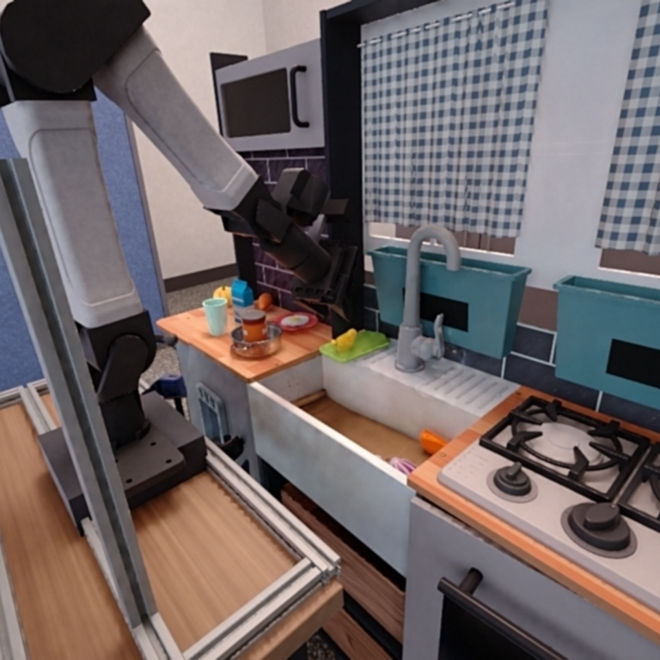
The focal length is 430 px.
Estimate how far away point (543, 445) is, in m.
0.493
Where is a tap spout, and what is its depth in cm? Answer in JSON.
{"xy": [411, 278], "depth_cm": 65.5}
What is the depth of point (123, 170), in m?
1.793
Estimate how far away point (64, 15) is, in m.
0.334
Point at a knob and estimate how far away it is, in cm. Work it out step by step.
Pixel: (605, 536)
Opposite edges: (598, 549), (599, 502)
Apparent size = sqrt((599 - 598)^2 + (549 - 502)^2) = 47 px
Actual size ≈ 4.0 cm
Depth = focal length * actual size / apparent size = 430 * 4.0 / 47 = 36.6 cm
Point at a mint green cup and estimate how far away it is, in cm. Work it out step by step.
Pixel: (219, 326)
Opposite edges: (214, 299), (218, 335)
Apparent size = sqrt((218 - 214)^2 + (335 - 299)^2) = 36 px
Actual size ≈ 7.7 cm
Depth = focal length * actual size / apparent size = 430 * 7.7 / 36 = 92.0 cm
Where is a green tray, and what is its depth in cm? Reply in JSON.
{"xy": [372, 342], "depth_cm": 79.1}
